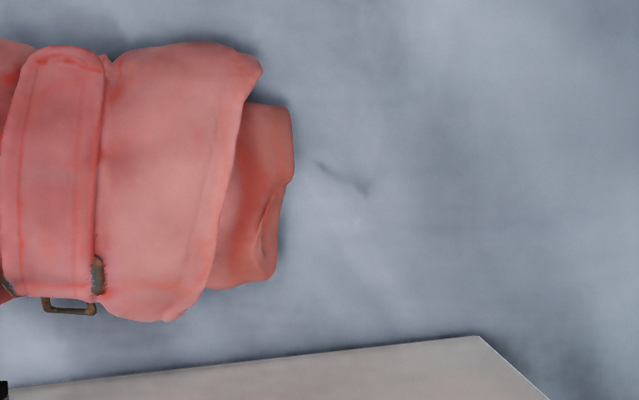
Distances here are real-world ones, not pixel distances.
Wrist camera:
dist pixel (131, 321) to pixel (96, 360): 2.0 centimeters
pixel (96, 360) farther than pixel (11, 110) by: 6.1 centimeters
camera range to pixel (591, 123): 21.5 centimeters
